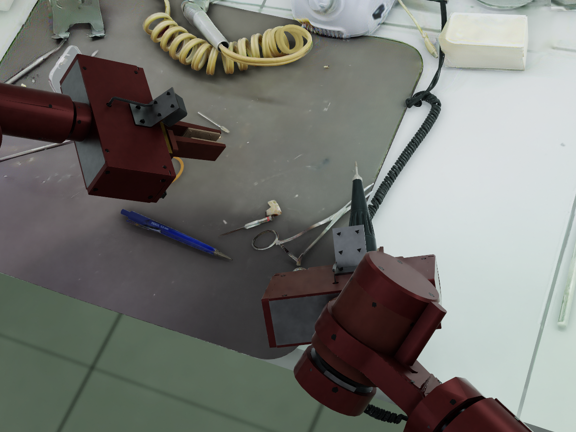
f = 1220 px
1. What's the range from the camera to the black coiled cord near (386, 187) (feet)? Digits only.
4.0
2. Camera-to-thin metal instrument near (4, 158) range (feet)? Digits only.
4.5
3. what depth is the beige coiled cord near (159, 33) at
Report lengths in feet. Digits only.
4.6
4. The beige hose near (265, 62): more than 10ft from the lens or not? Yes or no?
No
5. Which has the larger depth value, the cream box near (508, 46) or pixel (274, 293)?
cream box near (508, 46)
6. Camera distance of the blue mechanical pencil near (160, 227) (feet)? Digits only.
4.1
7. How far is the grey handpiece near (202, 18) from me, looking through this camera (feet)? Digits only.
4.5
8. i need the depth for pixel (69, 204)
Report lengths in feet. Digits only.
4.3
